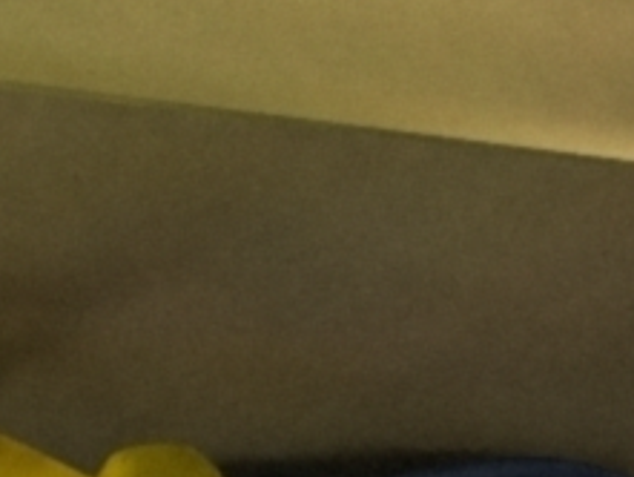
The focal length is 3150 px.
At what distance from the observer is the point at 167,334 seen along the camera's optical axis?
0.588 meters

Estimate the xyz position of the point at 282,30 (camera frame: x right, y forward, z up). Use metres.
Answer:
(-0.004, 0.411, 0.027)

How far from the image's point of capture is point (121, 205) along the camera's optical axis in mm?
535

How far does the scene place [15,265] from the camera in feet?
1.817

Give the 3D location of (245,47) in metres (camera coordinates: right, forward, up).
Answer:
(-0.009, 0.407, 0.025)

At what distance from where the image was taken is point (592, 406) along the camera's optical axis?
2.101ft

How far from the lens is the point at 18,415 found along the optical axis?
0.619 m

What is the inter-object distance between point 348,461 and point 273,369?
56mm

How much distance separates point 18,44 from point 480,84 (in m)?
0.069

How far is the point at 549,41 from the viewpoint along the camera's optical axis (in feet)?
1.425

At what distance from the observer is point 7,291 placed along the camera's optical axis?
0.564 m

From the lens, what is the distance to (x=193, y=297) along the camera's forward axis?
1.878 ft

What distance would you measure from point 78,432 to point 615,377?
10.7cm

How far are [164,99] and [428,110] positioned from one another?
0.131 feet

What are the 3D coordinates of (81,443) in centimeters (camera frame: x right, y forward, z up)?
(-4.7, 63.6, -4.1)

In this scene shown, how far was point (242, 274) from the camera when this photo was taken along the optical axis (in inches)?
22.24
